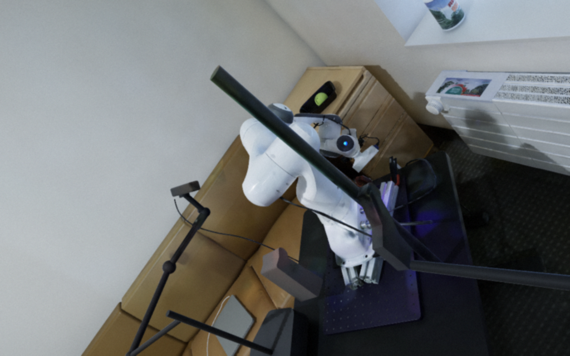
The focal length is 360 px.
**Depth estimate for the surface at x=250, y=222, please.**
In this image, the depth of the surface at x=250, y=222 is roughly 2.09 m.

**Which is closer: the surface at x=453, y=270, the surface at x=262, y=1?**
The surface at x=453, y=270 and the surface at x=262, y=1 differ in depth, and the closer of them is the surface at x=453, y=270.

**Who is nearer to the camera, the cabinet drawer seen at x=364, y=104 or the surface at x=175, y=298?**
Of the cabinet drawer seen at x=364, y=104 and the surface at x=175, y=298, nearest the camera position is the cabinet drawer seen at x=364, y=104.

**Looking at this photo, what's the depth of the surface at x=445, y=171?**
The surface at x=445, y=171 lies at roughly 1.06 m from the camera.

**How far do you reckon the surface at x=250, y=222 is from the cabinet drawer seen at x=364, y=104?**
distance from the surface at x=250, y=222 to the cabinet drawer seen at x=364, y=104 is roughly 0.90 m

